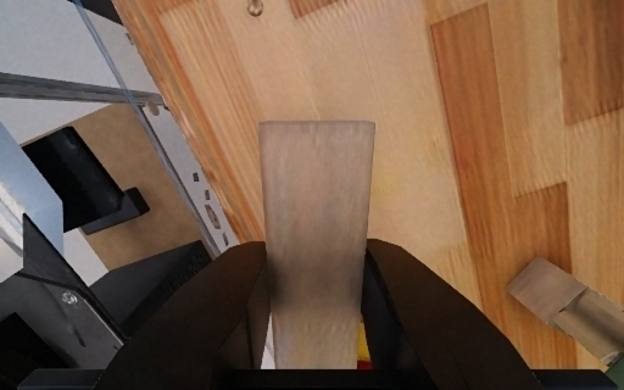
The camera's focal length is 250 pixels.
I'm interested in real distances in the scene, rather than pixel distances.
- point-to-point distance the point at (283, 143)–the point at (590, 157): 181 mm
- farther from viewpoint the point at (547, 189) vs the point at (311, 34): the point at (547, 189)
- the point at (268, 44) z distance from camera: 123 mm
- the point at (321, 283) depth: 73 mm
